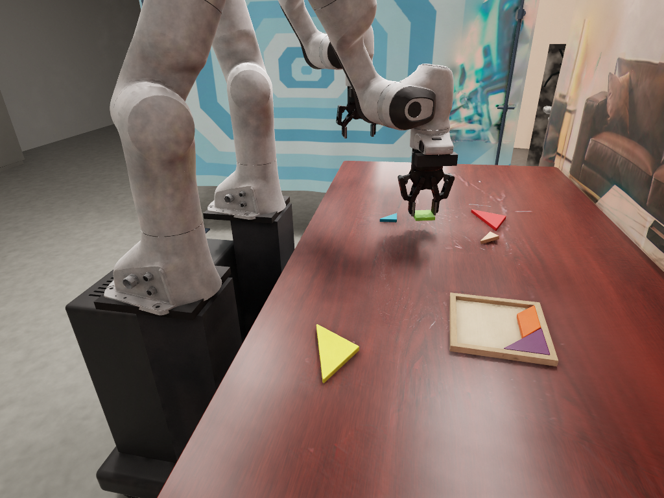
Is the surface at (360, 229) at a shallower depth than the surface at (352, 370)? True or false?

false

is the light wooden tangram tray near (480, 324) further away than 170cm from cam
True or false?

false

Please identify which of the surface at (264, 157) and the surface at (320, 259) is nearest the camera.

the surface at (320, 259)

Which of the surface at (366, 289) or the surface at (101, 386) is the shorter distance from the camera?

the surface at (366, 289)

